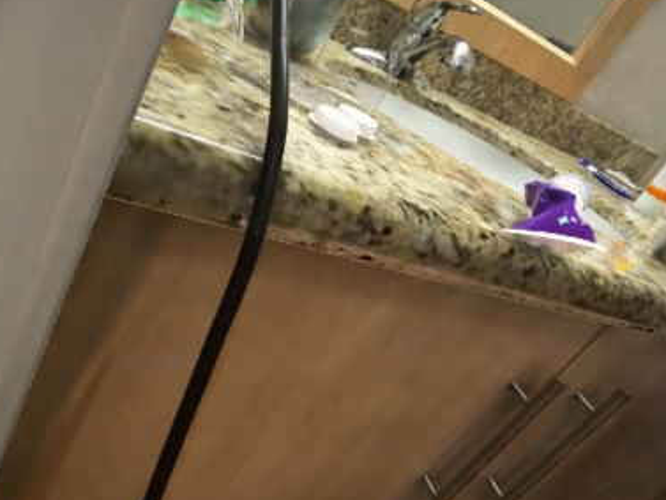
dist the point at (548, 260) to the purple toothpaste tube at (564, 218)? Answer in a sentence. My estimate is 3.5 cm.
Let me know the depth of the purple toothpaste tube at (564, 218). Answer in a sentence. It's roughly 31.5 cm from the lens.
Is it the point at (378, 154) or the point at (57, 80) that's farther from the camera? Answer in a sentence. The point at (378, 154) is the farther one.
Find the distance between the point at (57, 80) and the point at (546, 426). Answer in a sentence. It comes to 54.7 cm.
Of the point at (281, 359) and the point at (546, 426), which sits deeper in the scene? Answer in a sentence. I'd go with the point at (546, 426).
